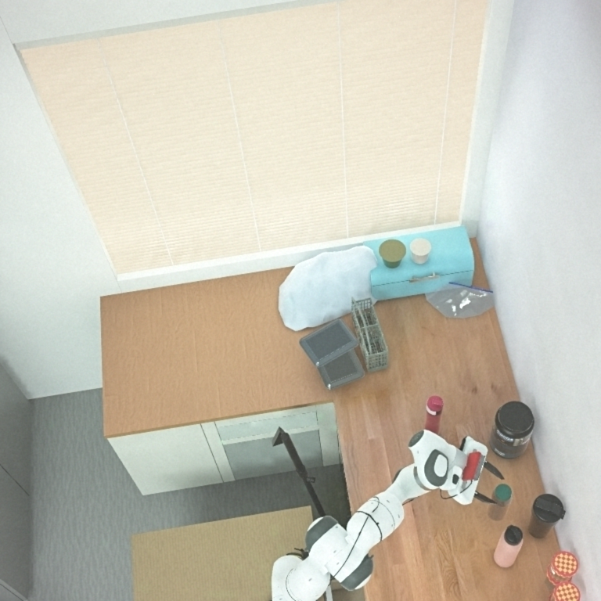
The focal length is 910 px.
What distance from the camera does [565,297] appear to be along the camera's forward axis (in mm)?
2544

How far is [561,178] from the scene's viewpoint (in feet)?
7.98

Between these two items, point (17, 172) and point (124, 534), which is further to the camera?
point (124, 534)

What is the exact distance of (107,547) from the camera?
3862 millimetres

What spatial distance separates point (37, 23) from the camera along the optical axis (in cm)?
247.9

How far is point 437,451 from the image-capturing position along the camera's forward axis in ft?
9.02

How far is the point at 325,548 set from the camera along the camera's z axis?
2.51 metres

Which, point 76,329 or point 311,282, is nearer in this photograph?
point 311,282

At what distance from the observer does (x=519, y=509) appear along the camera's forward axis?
120.24 inches

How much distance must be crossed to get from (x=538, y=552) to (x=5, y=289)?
85.56 inches

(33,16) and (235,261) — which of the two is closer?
(33,16)

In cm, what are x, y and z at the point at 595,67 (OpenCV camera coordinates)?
(67.4, -53.1, 206.8)

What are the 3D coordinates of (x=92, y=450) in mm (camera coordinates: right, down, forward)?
(-941, 679, 4103)

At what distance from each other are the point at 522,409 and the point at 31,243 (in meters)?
1.82

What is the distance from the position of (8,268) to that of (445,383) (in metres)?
1.68

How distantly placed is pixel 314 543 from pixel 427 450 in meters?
0.47

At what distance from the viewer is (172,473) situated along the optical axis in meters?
3.72
